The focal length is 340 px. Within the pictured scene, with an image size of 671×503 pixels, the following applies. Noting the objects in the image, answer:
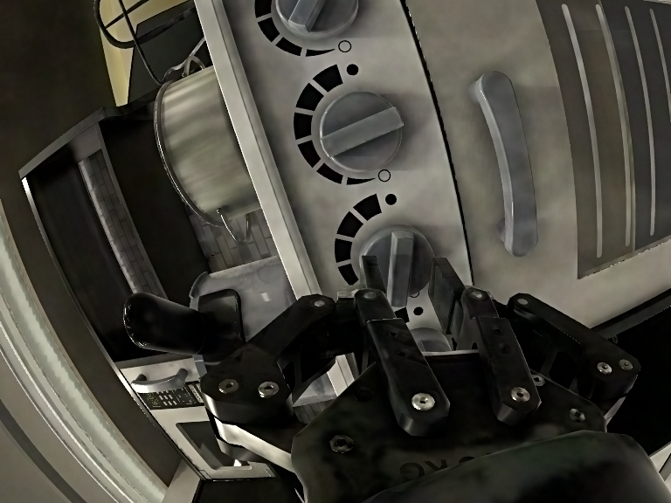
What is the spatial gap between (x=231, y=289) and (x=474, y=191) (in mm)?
163

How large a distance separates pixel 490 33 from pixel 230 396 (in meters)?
0.201

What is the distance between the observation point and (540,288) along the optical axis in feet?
0.657

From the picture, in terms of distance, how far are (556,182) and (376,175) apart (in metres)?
0.112

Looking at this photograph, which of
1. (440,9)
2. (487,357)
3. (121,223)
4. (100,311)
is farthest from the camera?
(121,223)

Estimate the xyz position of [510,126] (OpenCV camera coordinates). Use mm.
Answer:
(82, -59, 139)

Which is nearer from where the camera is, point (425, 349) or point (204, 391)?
point (204, 391)

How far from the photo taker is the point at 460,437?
66 mm

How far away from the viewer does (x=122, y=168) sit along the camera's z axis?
33.5cm

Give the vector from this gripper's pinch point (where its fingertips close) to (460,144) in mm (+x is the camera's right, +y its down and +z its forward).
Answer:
(33, -69, 0)

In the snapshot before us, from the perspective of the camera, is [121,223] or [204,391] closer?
[204,391]

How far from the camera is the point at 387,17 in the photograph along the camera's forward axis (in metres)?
0.146

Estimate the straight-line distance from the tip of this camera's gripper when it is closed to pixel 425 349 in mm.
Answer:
59

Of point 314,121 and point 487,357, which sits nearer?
point 487,357

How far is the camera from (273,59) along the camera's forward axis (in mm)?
156

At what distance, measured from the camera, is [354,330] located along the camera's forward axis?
121 millimetres

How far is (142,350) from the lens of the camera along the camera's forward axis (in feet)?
1.401

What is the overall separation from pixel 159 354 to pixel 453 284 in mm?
409

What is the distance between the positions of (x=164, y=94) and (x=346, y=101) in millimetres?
128

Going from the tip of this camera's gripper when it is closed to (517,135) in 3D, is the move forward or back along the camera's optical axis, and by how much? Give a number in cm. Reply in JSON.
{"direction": "back", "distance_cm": 3.0}

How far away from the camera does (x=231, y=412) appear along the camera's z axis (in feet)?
0.248

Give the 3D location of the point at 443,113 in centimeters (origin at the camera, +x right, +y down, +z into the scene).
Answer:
(5.7, -7.3, 16.4)

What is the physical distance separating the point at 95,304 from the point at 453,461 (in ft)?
1.703

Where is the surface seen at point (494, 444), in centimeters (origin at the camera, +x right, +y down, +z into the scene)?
(3.6, 4.4, 6.3)

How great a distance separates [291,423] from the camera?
0.079m

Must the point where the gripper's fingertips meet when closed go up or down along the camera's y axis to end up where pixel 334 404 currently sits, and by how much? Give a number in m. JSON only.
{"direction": "down", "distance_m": 0.026}

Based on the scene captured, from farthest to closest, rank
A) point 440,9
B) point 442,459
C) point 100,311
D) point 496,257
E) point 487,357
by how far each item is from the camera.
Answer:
point 100,311
point 496,257
point 440,9
point 487,357
point 442,459
